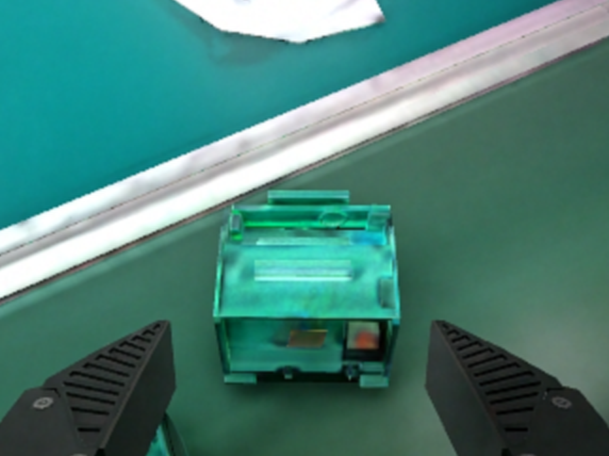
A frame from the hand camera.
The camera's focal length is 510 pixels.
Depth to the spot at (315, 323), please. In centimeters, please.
20.4 centimeters

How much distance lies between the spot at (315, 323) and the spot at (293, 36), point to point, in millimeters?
194 millimeters

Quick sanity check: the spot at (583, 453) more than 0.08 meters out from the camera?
yep

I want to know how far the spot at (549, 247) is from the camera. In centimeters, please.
26.1 centimeters

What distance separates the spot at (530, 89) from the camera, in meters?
0.310 meters

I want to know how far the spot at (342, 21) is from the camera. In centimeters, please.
32.6 centimeters

